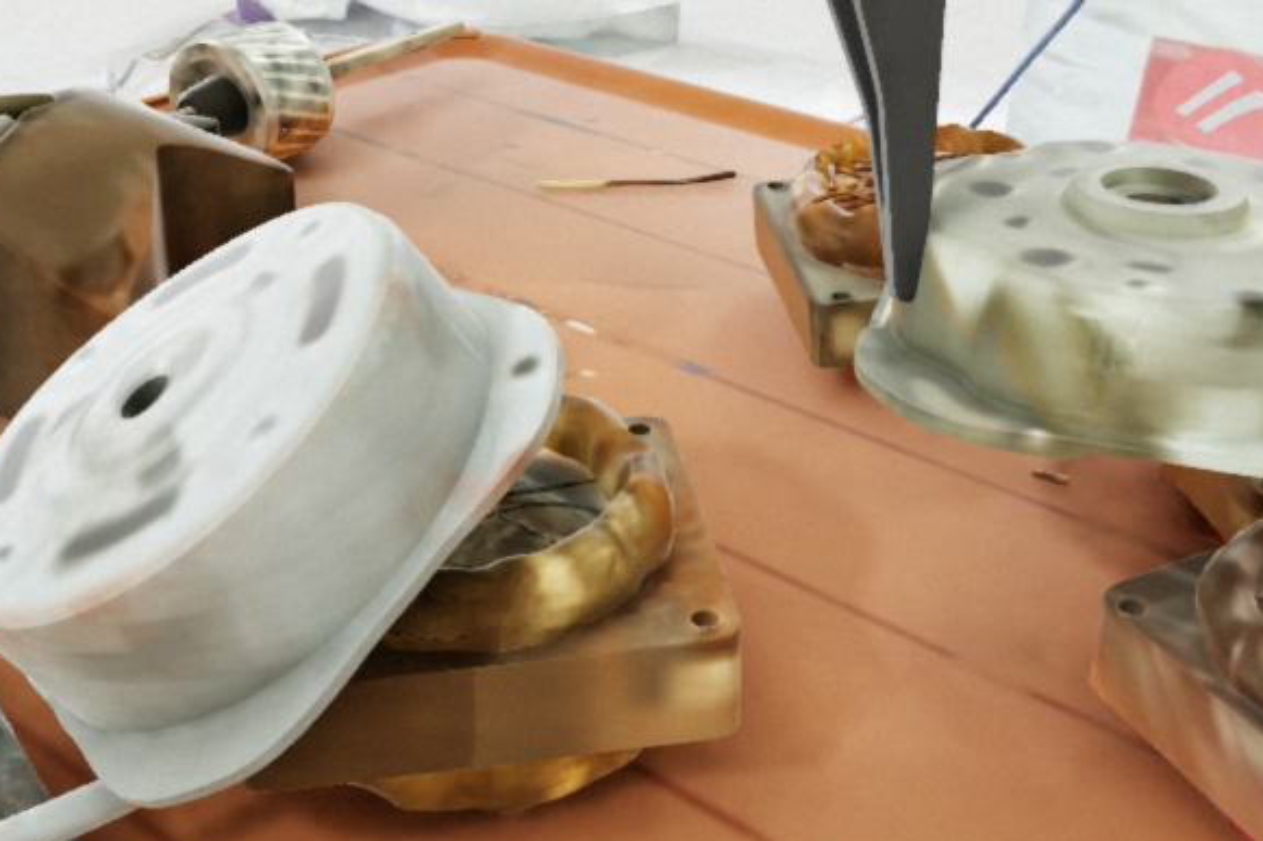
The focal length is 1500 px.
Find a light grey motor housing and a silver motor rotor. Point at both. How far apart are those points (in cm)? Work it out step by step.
Light grey motor housing: at (251, 411), depth ≈ 19.7 cm
Silver motor rotor: at (277, 114), depth ≈ 45.8 cm
Offset across the image ≈ 11.7 cm
Depth offset = 45.8 - 19.7 = 26.1 cm
Straight-line distance = √(offset across the image² + depth offset²) = √(11.7² + 26.1²) = 28.6 cm
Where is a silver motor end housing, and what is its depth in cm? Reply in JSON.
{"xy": [1016, 346], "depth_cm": 22.0}
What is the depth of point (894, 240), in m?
0.233
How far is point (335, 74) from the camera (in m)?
0.503
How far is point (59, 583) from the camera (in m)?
0.193
